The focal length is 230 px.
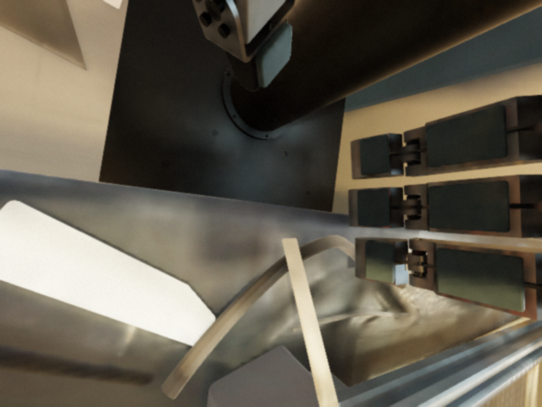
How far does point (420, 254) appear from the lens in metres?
0.132

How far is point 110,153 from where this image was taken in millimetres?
415

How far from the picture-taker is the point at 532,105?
0.095 m

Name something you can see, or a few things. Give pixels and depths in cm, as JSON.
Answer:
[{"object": "curved beige strip", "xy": [240, 302], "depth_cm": 11.2}, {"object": "white flat strip", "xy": [42, 238], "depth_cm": 8.0}]

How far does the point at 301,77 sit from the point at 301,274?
0.317 m

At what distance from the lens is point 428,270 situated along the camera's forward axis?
127 millimetres

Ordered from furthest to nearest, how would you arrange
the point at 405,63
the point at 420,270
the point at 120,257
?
the point at 405,63, the point at 420,270, the point at 120,257

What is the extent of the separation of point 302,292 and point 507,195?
3.79 inches

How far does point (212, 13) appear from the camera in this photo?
0.077 m

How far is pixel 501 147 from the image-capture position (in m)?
0.098

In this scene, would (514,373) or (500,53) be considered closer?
(514,373)

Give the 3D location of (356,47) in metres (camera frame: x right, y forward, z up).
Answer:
(0.097, 0.262, 0.176)

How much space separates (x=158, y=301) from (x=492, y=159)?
157 mm

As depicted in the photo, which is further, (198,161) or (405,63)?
(198,161)

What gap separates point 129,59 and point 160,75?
0.171 ft

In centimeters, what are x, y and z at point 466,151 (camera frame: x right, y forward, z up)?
(9.1, 10.8, 2.4)

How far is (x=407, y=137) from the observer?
0.138 meters

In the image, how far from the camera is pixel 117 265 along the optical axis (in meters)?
0.092
